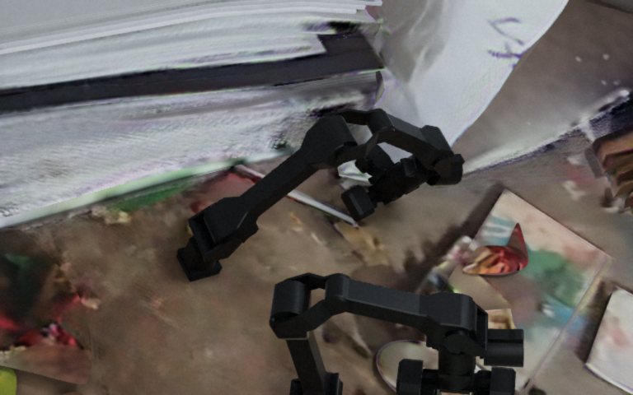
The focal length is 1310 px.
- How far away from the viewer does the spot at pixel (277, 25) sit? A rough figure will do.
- 2.4 meters
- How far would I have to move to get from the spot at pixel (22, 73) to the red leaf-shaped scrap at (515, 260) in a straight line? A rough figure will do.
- 1.1 meters
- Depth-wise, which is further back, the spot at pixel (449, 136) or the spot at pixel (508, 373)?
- The spot at pixel (449, 136)
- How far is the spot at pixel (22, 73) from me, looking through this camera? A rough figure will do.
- 2.1 meters
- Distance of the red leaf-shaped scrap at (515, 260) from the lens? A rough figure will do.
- 2.6 meters
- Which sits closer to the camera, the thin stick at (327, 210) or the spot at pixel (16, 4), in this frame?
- The spot at pixel (16, 4)
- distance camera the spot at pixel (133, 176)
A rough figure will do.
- 2.4 meters
